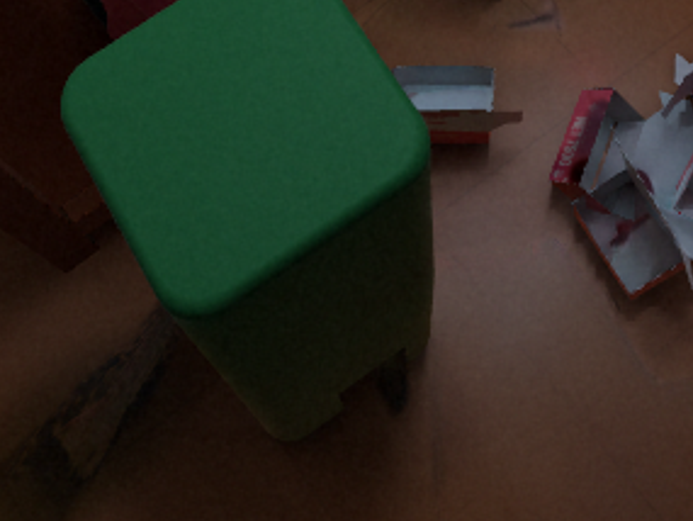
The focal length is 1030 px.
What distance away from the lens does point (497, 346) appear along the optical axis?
167.9 centimetres

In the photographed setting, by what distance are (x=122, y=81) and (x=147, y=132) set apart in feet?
0.20

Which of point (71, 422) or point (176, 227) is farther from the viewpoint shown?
point (71, 422)

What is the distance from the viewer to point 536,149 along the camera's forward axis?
1759 millimetres

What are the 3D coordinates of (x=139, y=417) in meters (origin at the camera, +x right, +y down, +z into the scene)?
(-0.338, 0.255, 1.715)

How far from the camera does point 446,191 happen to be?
5.766 ft

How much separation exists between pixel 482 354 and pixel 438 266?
16.3 cm

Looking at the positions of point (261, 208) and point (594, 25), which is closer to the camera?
point (261, 208)

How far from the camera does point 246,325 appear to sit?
3.334ft

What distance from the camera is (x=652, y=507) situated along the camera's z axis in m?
1.59

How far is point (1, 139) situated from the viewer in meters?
1.73

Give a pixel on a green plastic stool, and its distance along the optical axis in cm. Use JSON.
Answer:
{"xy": [258, 266], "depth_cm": 93.7}

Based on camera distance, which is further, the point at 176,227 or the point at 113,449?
the point at 113,449

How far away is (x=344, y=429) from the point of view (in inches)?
65.85

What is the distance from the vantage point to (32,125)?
173.0 cm

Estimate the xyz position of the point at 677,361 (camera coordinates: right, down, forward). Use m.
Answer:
(0.526, 0.160, 1.641)

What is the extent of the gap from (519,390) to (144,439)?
611 mm

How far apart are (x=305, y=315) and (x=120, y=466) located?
726mm
